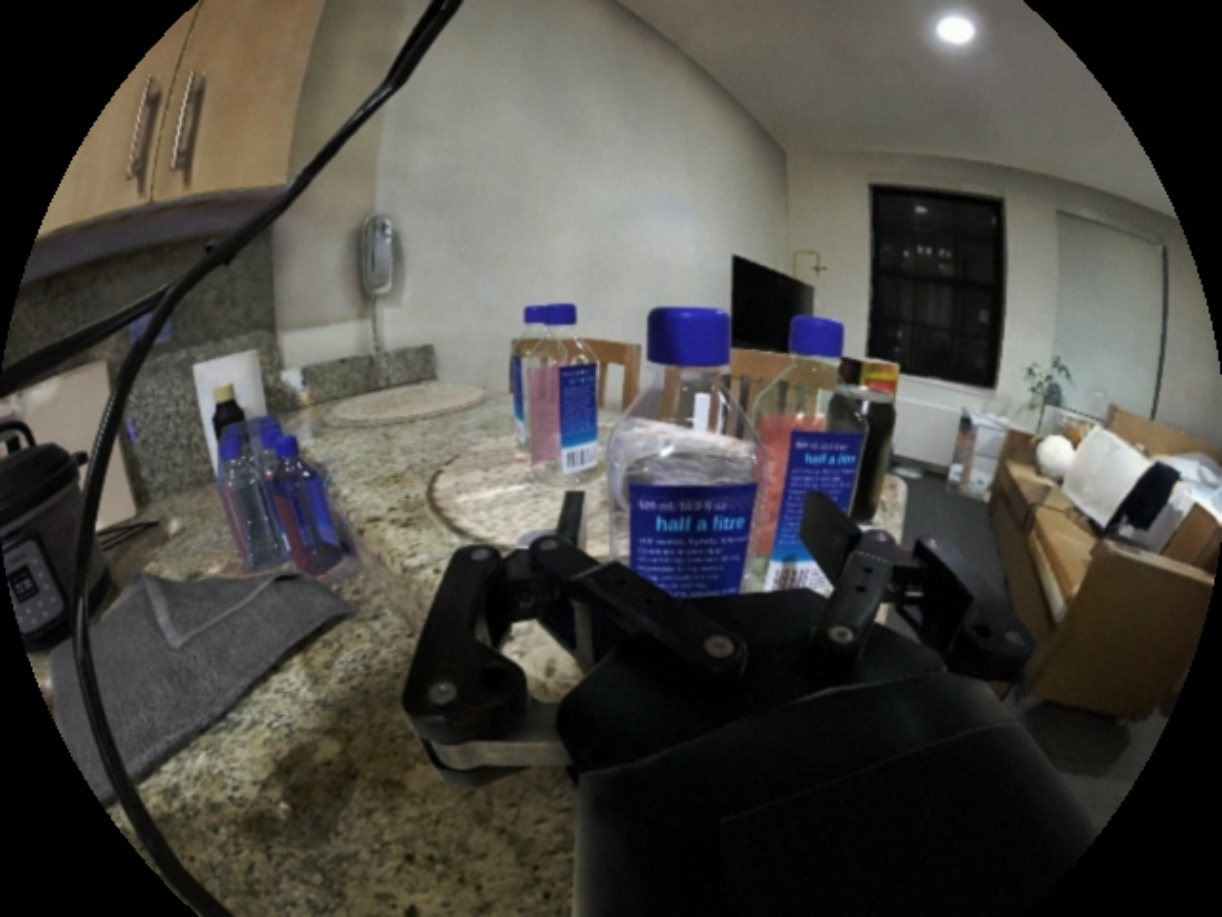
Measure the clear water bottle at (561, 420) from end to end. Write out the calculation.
Actual span ~ 15.6 cm
Endpoints: (560, 325), (563, 486)
Span in pixels = sqrt((563 - 560)**2 + (486 - 325)**2) = 161 px
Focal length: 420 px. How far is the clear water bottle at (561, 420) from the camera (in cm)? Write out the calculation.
Distance from the camera = focal length * actual span / span in pixels = 420 * 15.6 / 161 = 40.7 cm
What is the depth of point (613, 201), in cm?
157.6
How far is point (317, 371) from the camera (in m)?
0.889
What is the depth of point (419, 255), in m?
1.039
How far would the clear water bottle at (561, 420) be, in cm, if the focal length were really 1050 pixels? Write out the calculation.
Distance from the camera = focal length * actual span / span in pixels = 1050 * 15.6 / 161 = 101.7 cm
